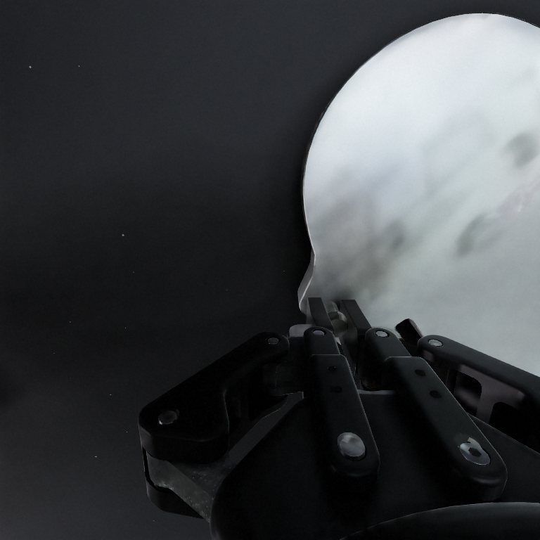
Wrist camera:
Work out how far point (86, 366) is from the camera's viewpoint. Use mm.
about 213 millimetres
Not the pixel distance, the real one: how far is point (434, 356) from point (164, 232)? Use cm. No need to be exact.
about 15 centimetres
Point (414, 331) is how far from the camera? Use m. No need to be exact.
about 0.20 metres
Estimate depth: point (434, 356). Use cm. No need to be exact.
about 11 centimetres
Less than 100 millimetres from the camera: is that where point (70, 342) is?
no
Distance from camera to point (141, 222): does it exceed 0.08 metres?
yes
